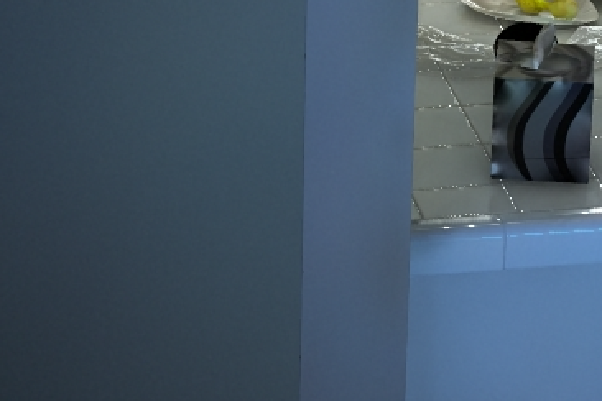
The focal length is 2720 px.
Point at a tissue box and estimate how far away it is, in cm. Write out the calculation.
Location: (532, 114)
Edges: (493, 109), (592, 114)
Apparent size = sqrt((592 - 493)^2 + (114 - 109)^2) = 99 px
True size ≈ 11.3 cm
Distance from the camera = focal length * true size / apparent size = 2720 * 11.3 / 99 = 310.5 cm
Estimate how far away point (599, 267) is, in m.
3.08
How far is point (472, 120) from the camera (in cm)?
328.7
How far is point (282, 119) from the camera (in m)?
2.86
